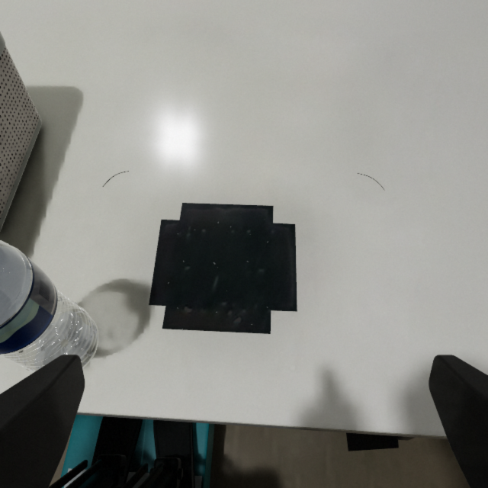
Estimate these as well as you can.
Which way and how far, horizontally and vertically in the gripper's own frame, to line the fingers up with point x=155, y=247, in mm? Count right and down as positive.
[-98, 96]

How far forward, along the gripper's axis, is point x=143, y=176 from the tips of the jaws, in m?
0.386

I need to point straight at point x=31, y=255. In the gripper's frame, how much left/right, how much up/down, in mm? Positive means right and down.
[-230, 103]

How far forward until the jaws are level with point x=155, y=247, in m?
0.310

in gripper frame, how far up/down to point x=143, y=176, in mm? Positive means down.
36

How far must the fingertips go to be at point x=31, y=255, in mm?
396

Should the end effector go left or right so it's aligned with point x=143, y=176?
left

